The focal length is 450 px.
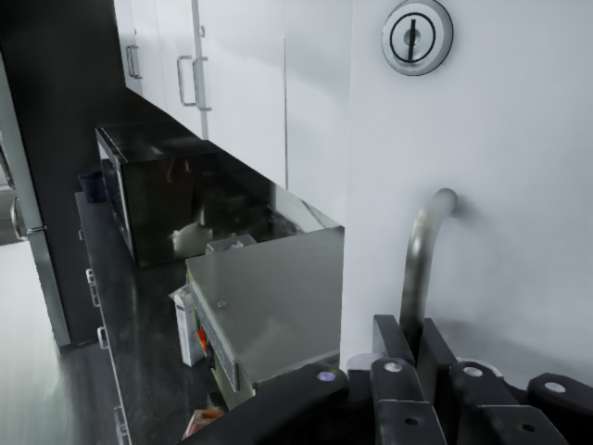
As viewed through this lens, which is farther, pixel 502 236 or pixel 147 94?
pixel 147 94

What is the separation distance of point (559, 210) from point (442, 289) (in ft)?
0.161

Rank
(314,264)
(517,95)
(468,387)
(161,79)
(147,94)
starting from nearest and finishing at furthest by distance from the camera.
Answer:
(468,387)
(517,95)
(314,264)
(161,79)
(147,94)

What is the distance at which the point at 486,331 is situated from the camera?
0.164m

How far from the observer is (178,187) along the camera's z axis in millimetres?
1354

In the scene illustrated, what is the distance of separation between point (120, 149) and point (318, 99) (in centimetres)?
102.5

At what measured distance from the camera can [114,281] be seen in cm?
131.9

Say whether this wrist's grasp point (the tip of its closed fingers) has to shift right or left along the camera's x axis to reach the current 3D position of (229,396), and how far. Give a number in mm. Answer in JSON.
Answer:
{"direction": "left", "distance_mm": 103}

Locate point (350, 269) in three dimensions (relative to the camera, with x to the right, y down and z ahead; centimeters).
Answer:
(2.3, 2.0, 18.7)

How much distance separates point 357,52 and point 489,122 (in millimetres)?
50

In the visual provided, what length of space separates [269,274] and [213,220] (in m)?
1.006

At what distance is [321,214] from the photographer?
127.3cm

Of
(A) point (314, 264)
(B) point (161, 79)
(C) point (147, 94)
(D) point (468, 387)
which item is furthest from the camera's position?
(C) point (147, 94)

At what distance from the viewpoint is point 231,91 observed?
83.2cm

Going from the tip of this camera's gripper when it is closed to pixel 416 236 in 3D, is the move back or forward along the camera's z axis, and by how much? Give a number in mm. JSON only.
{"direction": "back", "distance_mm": 30}

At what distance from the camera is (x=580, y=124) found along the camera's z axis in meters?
0.127

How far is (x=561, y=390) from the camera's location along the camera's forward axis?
0.110 meters

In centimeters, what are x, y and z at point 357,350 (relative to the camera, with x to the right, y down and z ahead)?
(2.7, 5.8, 20.0)

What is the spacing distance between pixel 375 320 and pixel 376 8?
0.105 m

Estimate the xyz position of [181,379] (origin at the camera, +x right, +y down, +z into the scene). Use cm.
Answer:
(-24.5, 33.4, 94.8)

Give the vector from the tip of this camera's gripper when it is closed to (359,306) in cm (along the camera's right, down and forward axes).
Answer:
(-1.2, -0.8, 2.6)

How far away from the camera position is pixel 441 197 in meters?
0.145

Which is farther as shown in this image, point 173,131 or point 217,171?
point 173,131

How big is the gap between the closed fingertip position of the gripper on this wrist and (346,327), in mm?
38

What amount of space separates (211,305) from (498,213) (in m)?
0.324

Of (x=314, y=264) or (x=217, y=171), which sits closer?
(x=314, y=264)

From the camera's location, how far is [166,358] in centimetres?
101.0
